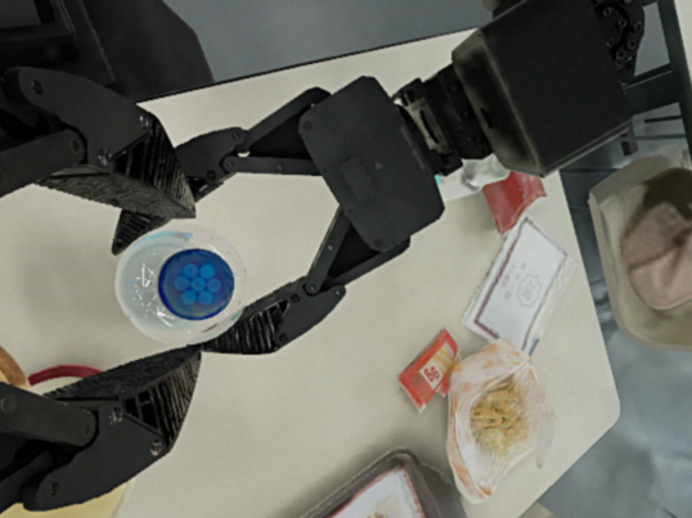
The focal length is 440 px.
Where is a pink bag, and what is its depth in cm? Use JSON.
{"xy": [659, 230], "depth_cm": 110.2}
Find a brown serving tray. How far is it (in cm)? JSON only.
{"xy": [454, 516], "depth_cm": 49.9}
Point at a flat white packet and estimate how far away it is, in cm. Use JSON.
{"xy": [531, 256], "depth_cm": 58.5}
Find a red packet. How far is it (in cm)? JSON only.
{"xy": [436, 363], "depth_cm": 49.9}
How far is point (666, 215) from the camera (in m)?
1.10
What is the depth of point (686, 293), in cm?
113.6
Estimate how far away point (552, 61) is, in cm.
11.9
